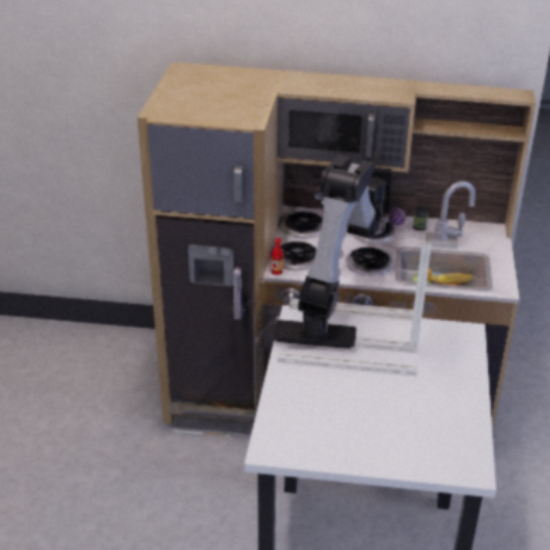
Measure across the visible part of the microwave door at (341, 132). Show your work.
Physical size ≈ 26.9 cm
Opposite edges: (277, 127), (376, 135)
Size in the image = √((376 − 277)² + (135 − 127)²) = 99 px
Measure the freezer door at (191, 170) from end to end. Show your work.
Physical size ≈ 25.9 cm
Opposite edges: (150, 167), (252, 175)
Size in the image = √((252 − 150)² + (175 − 167)²) = 102 px
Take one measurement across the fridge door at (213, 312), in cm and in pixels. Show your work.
Physical size ≈ 25.4 cm
Opposite edges: (164, 312), (254, 312)
Size in the image = 254 − 164 = 90 px
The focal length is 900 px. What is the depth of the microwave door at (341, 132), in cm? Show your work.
Distance from the camera = focal length × physical size ÷ size in the image = 900 × 26.9 ÷ 99 = 244.5 cm
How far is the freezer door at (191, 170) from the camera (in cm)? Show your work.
Distance from the camera = focal length × physical size ÷ size in the image = 900 × 25.9 ÷ 102 = 228.5 cm
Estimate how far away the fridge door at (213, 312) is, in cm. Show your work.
Distance from the camera = focal length × physical size ÷ size in the image = 900 × 25.4 ÷ 90 = 254.0 cm
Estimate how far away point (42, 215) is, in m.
2.955
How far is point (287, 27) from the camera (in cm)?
252.8
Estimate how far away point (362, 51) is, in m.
2.550
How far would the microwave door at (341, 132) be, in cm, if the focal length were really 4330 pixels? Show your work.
Distance from the camera = focal length × physical size ÷ size in the image = 4330 × 26.9 ÷ 99 = 1176.5 cm
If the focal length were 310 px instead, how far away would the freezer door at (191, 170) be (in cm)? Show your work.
Distance from the camera = focal length × physical size ÷ size in the image = 310 × 25.9 ÷ 102 = 78.7 cm
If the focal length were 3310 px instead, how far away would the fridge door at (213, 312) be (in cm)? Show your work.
Distance from the camera = focal length × physical size ÷ size in the image = 3310 × 25.4 ÷ 90 = 934.2 cm
